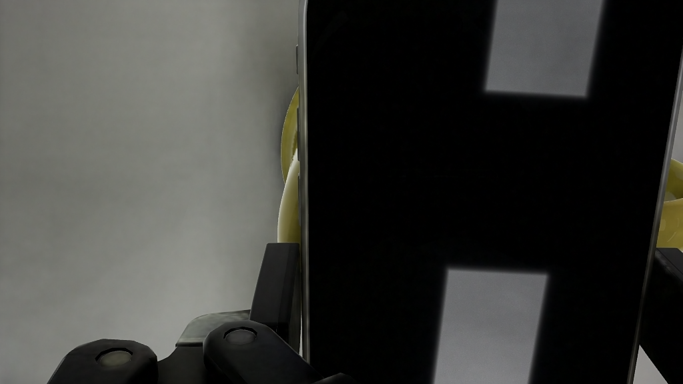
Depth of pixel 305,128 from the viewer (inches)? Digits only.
5.6
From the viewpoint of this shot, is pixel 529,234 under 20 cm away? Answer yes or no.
Yes.
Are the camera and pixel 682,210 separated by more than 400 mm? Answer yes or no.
No.
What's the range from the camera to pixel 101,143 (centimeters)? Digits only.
25.8
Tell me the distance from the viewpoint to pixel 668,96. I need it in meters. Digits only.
0.141
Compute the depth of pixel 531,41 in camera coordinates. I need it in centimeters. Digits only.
13.7
